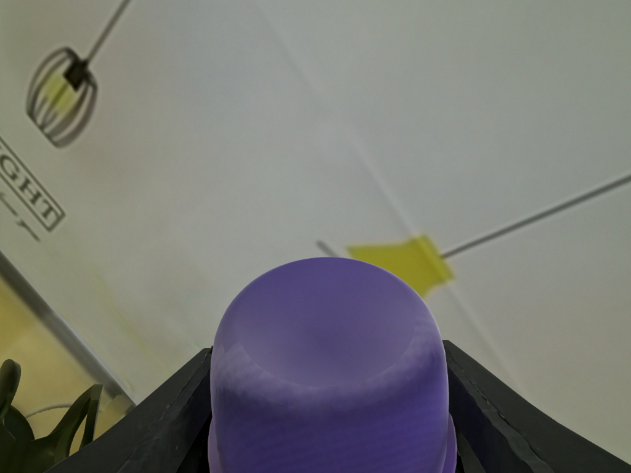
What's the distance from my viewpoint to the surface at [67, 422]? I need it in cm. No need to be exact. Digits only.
18

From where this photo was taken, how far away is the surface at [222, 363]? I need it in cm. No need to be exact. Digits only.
6

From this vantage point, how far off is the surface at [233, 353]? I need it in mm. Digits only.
61

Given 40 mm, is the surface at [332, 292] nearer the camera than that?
No.

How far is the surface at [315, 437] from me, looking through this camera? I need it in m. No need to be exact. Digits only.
0.05

